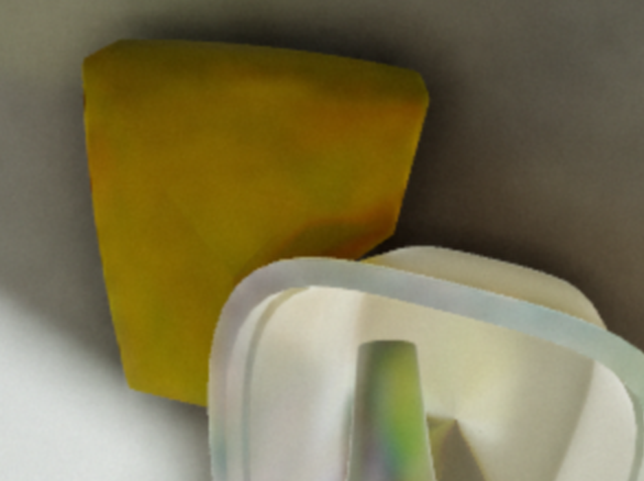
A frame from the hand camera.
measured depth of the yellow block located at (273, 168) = 10.6 cm
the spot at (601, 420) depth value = 9.7 cm
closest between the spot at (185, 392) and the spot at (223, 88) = The spot at (223, 88)
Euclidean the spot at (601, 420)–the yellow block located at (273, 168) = 9.3 cm
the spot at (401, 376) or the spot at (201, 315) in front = The spot at (401, 376)
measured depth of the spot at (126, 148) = 10.4 cm
